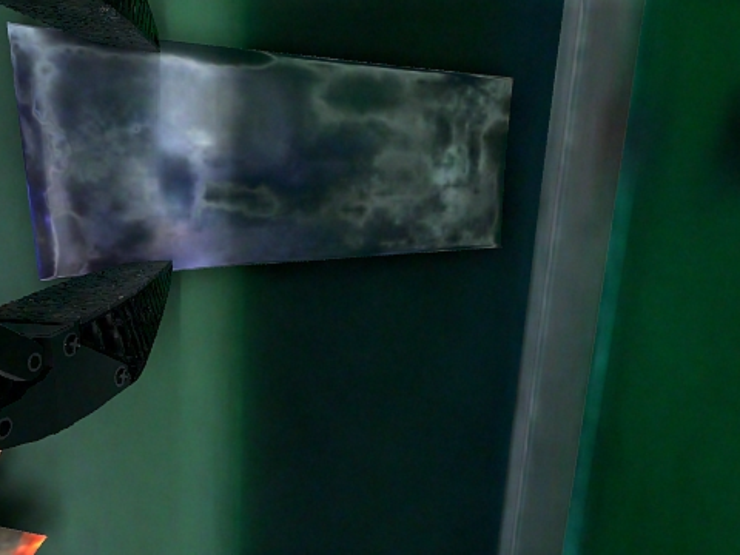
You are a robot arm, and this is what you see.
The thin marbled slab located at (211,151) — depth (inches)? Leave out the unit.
7.3
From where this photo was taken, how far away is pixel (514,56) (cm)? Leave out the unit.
24.1
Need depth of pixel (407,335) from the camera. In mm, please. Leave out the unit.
247
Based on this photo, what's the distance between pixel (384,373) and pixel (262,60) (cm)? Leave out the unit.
14.6
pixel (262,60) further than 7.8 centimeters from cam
Yep.
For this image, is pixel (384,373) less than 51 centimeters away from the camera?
Yep.
